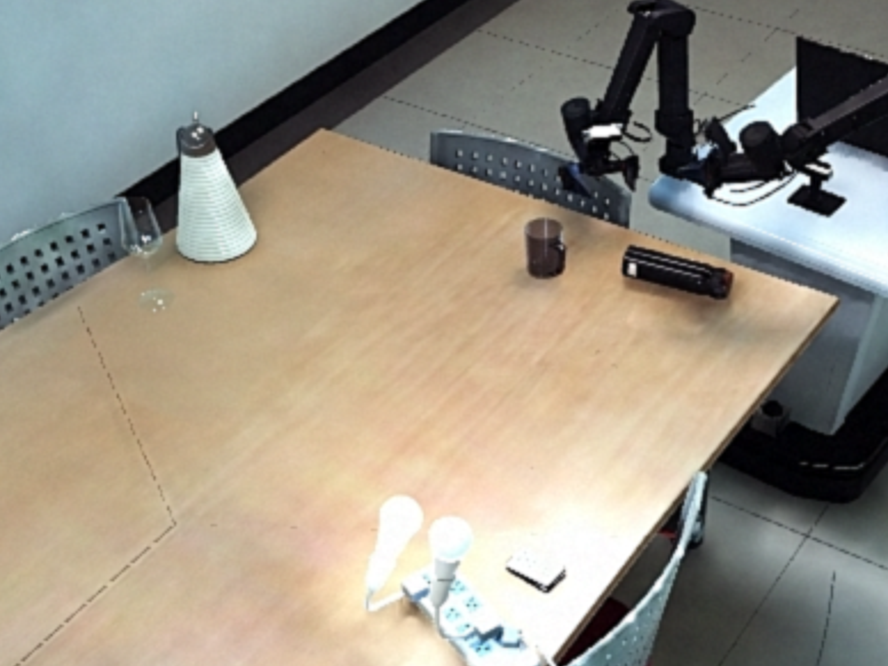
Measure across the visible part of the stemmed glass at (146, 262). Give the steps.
True size ≈ 23.1 cm
Opposite edges: (132, 197), (157, 311)
Size in pixels = √((157 - 132)² + (311 - 197)²) = 117 px
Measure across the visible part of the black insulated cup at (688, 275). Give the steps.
True size ≈ 22.8 cm
Opposite edges: (622, 259), (731, 286)
Size in pixels = √((731 - 622)² + (286 - 259)²) = 112 px
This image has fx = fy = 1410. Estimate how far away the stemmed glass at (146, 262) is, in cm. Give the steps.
Distance = focal length × true size / size in pixels = 1410 × 23.1 / 117 = 278.4 cm
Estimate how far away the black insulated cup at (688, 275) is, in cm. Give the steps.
Distance = focal length × true size / size in pixels = 1410 × 22.8 / 112 = 287.0 cm
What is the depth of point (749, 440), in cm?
346.8
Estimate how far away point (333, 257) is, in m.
2.924
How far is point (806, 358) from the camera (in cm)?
336.6
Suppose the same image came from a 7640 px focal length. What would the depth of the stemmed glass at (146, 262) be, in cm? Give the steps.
Distance = focal length × true size / size in pixels = 7640 × 23.1 / 117 = 1508.4 cm
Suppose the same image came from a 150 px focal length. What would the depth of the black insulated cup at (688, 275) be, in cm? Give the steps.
Distance = focal length × true size / size in pixels = 150 × 22.8 / 112 = 30.5 cm
